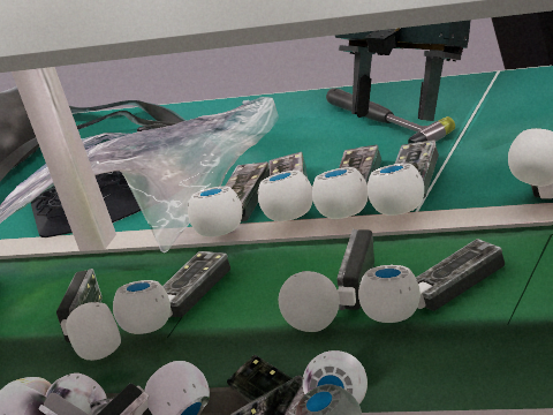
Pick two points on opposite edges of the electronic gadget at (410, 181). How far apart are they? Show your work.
Physical span ~ 5.4 cm
Edge pixels: (395, 164), (425, 197)
Span in pixels = sqrt((425 - 395)**2 + (197 - 164)**2) = 45 px
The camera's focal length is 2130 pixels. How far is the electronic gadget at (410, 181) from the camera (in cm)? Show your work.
Depth = focal length * physical span / span in pixels = 2130 * 5.4 / 45 = 255.6 cm
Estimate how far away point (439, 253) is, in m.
2.381
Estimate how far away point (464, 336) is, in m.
2.212
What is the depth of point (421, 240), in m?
2.419
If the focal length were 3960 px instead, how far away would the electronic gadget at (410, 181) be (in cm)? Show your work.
Depth = focal length * physical span / span in pixels = 3960 * 5.4 / 45 = 475.2 cm
